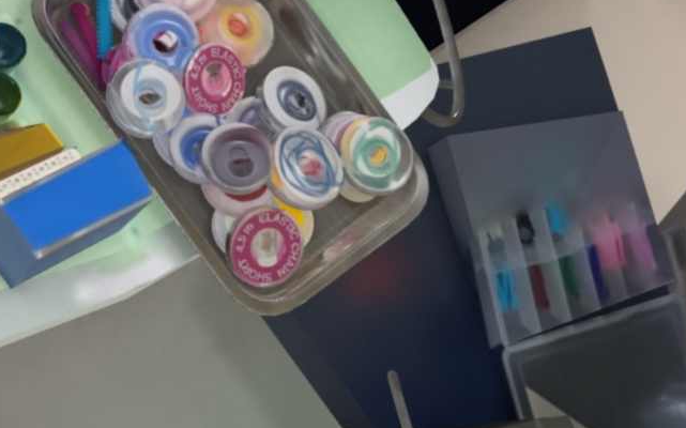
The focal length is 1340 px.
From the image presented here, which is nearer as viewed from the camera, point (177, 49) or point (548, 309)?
point (177, 49)

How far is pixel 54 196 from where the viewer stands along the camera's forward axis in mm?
815

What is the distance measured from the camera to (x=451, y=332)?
1.540 m

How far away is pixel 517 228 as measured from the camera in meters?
1.543

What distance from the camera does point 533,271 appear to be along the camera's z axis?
1547 millimetres

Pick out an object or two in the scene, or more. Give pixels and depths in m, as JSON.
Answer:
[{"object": "blue topped box", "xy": [9, 238], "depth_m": 0.818}, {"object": "storage box", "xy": [569, 226], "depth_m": 1.575}, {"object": "elastic spool", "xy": [268, 254], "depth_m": 0.930}]

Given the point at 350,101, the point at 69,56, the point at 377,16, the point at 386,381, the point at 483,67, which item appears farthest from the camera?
the point at 483,67

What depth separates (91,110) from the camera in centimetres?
93.5

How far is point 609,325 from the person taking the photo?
158.0 cm

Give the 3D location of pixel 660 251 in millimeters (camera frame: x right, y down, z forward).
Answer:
(380, 45, 1605)

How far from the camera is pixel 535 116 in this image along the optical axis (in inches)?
64.21

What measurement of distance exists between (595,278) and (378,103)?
64.7cm

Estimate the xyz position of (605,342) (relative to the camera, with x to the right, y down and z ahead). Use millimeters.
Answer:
(308, 151, 1574)

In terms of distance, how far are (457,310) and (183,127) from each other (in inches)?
27.17

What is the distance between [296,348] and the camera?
5.102 feet

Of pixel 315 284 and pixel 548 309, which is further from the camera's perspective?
pixel 548 309

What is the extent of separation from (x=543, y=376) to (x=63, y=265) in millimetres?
774

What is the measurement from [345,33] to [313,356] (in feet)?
1.877
